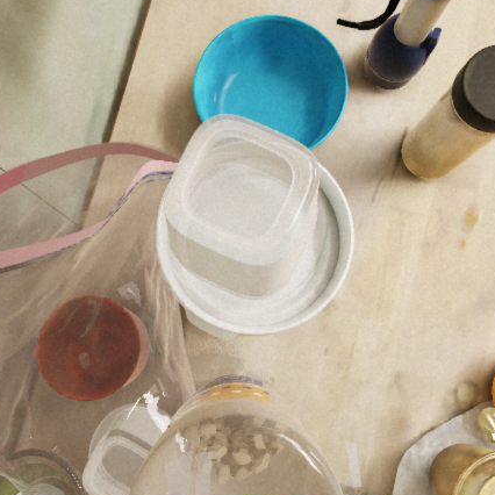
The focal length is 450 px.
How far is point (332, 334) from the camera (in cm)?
35.6
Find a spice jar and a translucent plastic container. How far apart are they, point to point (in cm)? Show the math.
Spice jar: pixel (428, 138), depth ≈ 32.0 cm
Translucent plastic container: pixel (270, 214), depth ≈ 15.1 cm
Offset in the image plane ≈ 15.5 cm
Depth offset = 32.0 − 15.1 = 16.9 cm
Total distance = √(offset in the image plane² + depth offset²) = √(15.5² + 16.9²) = 22.9 cm
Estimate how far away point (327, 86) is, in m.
0.359
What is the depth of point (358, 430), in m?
0.348
